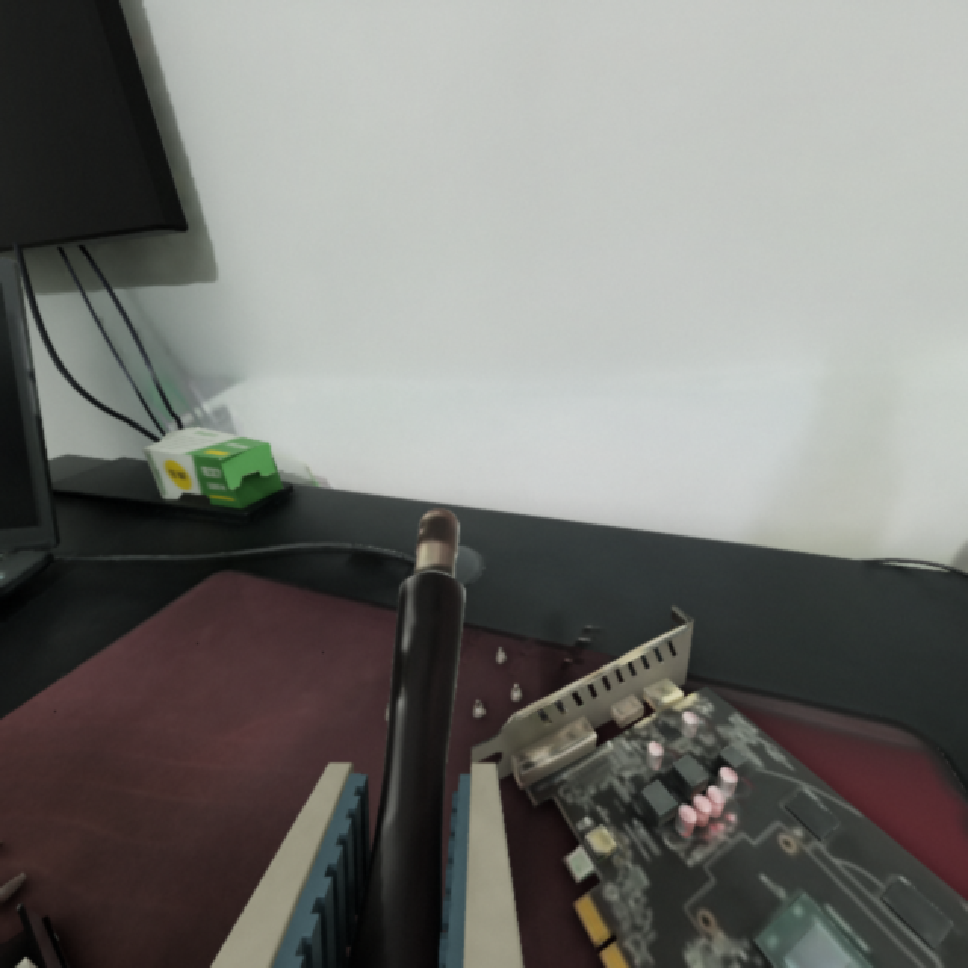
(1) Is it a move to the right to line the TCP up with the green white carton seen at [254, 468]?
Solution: No.
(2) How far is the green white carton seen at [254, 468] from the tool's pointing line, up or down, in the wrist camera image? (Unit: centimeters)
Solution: Up: 4 centimetres.
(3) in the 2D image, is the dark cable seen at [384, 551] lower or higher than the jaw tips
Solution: Higher.
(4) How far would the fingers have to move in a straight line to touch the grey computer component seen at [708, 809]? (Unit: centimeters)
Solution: 14 centimetres.
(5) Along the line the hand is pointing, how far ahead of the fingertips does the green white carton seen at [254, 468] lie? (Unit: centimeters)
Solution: 34 centimetres.
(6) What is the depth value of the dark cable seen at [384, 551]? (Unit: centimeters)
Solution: 33 centimetres.
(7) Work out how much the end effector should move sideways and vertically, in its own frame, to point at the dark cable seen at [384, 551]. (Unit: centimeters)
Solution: Left: 7 centimetres; down: 2 centimetres.
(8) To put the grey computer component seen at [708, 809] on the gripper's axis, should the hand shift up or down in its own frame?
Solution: Down.
